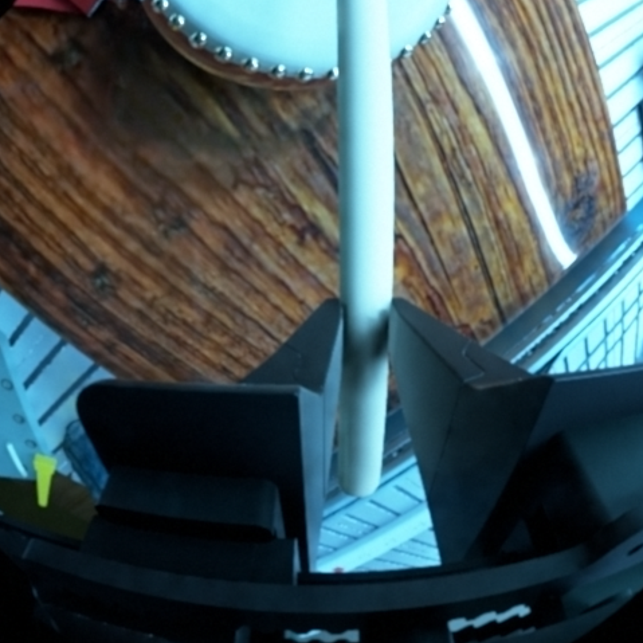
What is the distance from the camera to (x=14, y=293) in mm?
269

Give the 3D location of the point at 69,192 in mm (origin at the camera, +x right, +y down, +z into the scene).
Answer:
(-190, -94, 243)

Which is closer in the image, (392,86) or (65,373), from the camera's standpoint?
(392,86)

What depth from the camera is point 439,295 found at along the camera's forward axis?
1.311 ft

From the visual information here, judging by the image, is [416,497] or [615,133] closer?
[615,133]

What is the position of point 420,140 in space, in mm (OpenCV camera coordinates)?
(84, -150, 298)

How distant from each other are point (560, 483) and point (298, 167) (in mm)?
286

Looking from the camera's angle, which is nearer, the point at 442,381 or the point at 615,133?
the point at 442,381

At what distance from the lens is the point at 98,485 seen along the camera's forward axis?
36.6cm

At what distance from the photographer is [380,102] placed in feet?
0.30

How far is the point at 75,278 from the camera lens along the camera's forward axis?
0.28 metres

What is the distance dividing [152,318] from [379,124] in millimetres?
287

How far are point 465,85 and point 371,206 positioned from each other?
0.27 m

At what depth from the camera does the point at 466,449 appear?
0.206ft

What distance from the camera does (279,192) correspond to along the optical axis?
293 mm

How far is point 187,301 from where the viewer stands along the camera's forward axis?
12.74 inches

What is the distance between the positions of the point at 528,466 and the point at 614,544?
0.064ft

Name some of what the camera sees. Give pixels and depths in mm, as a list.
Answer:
- wooden drumstick [371, 124]: 92 mm
